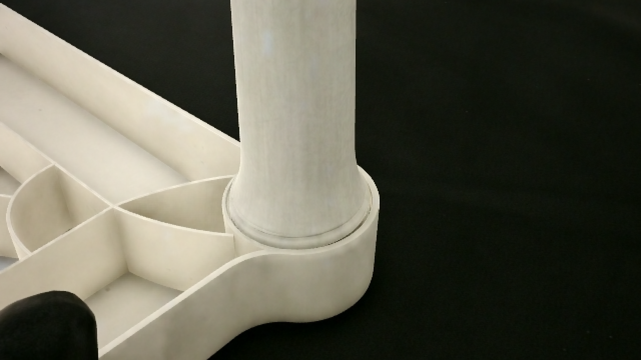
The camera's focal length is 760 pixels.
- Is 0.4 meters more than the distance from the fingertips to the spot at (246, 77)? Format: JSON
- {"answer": true}
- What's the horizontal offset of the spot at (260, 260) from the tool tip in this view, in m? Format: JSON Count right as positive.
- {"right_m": -0.028}
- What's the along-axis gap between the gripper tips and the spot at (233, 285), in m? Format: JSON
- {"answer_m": 0.122}
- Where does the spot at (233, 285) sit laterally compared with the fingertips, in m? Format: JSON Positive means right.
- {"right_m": -0.038}
